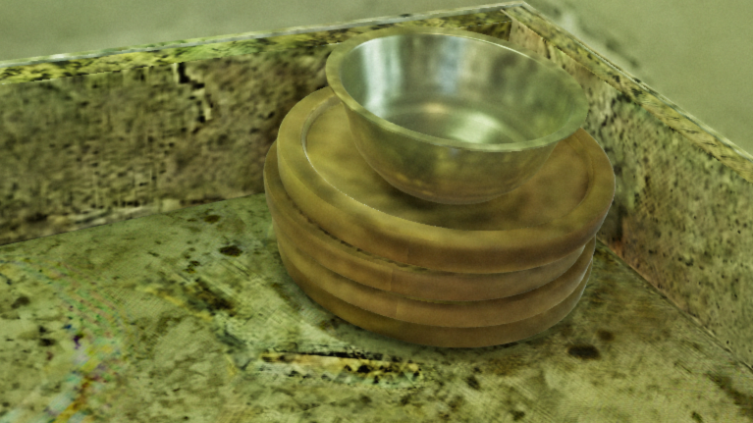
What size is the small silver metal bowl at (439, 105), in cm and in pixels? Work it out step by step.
Physical size ~ 12.4 cm
Edges: (346, 115), (586, 115)
Size in pixels = 586 - 346 = 240 px
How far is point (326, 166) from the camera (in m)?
0.644
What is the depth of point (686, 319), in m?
0.707
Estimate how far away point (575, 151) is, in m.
0.701
